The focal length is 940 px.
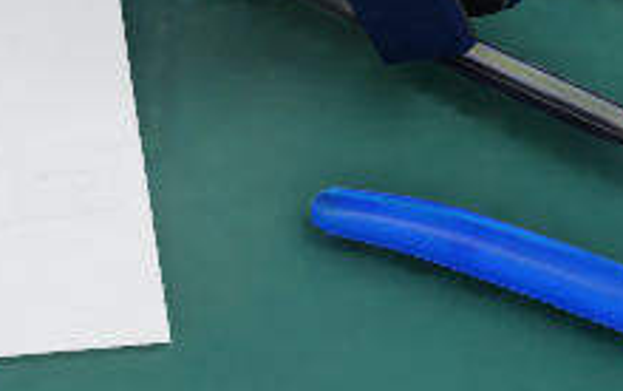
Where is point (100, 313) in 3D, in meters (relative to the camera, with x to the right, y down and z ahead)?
(-0.041, 0.023, 0.184)

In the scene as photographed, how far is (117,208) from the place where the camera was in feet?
0.654

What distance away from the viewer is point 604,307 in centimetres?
17.4

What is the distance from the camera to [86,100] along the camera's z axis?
22.2cm

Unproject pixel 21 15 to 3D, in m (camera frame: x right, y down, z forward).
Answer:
(-0.075, -0.047, 0.243)

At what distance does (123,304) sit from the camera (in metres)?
0.185

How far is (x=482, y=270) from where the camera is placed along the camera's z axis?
0.182 m

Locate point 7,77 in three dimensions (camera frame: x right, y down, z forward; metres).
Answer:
(-0.074, -0.029, 0.227)

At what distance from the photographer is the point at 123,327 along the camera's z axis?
0.596 feet

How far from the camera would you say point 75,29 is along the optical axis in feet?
0.782

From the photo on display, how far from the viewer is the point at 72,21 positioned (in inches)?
9.47

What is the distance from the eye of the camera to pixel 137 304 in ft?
0.606
